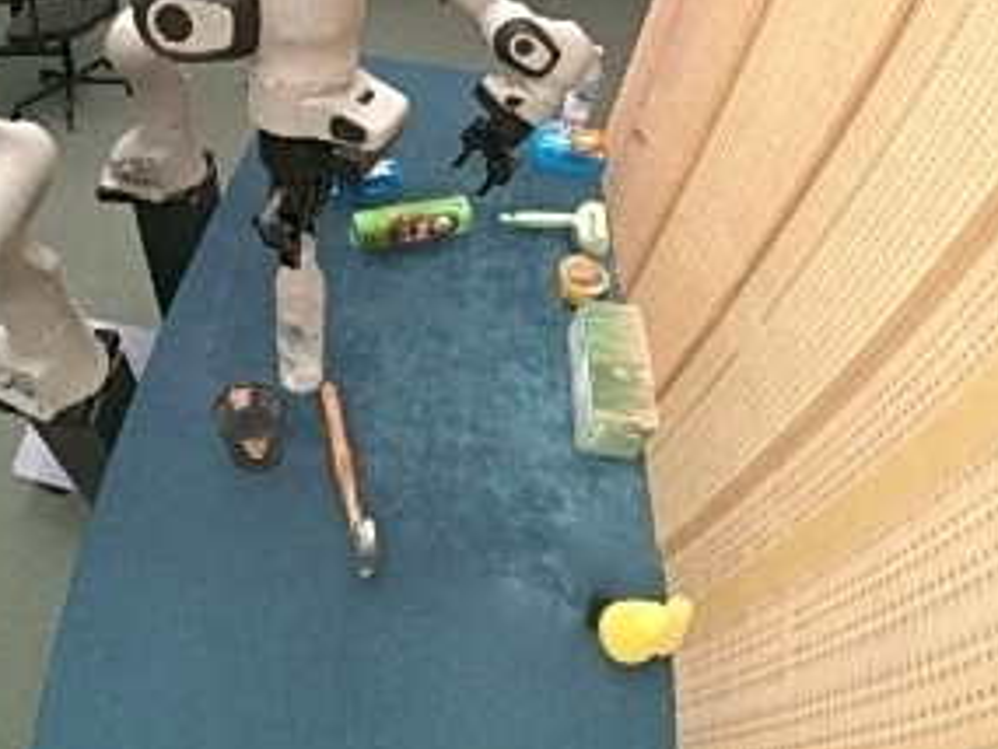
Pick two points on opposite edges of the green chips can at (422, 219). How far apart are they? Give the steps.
Physical span ≈ 21.3 cm
Opposite edges: (350, 232), (465, 213)
Apparent span = √((465 - 350)² + (232 - 213)²) = 117 px
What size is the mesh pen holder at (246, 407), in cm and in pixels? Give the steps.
Physical span ≈ 12.2 cm
Opposite edges: (248, 381), (248, 471)
Apparent span = 471 - 381 = 90 px
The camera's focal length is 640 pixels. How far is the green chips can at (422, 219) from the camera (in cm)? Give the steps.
Distance from the camera = focal length × physical span / apparent span = 640 × 21.3 / 117 = 116.5 cm
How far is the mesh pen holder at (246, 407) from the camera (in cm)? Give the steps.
Distance from the camera = focal length × physical span / apparent span = 640 × 12.2 / 90 = 86.8 cm
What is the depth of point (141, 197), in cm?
110.6
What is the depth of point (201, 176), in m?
1.159
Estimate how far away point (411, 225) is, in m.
1.116
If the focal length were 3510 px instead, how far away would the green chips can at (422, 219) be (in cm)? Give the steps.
Distance from the camera = focal length × physical span / apparent span = 3510 × 21.3 / 117 = 639.0 cm
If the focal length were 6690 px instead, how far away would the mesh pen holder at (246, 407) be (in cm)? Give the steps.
Distance from the camera = focal length × physical span / apparent span = 6690 × 12.2 / 90 = 906.9 cm
